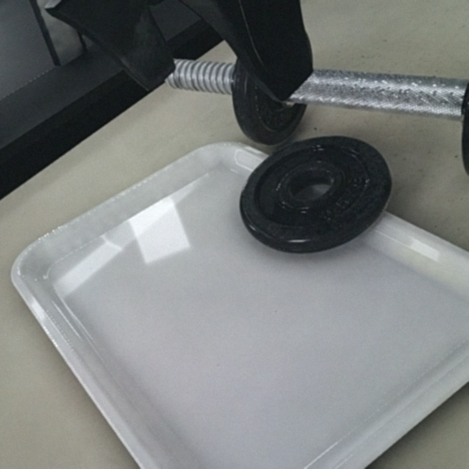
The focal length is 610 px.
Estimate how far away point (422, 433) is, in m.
0.263
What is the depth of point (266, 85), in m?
0.248
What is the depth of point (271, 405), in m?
0.288
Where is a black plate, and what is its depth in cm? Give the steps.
Pixel: (277, 230)
Opposite edges: (239, 210), (392, 178)
Size in the image = sqrt((392 - 239)**2 + (210 - 178)**2) = 156 px
Actual size ~ 9.2 cm
Distance from the camera = focal length * actual size / size in the image = 610 * 9.2 / 156 = 36.0 cm
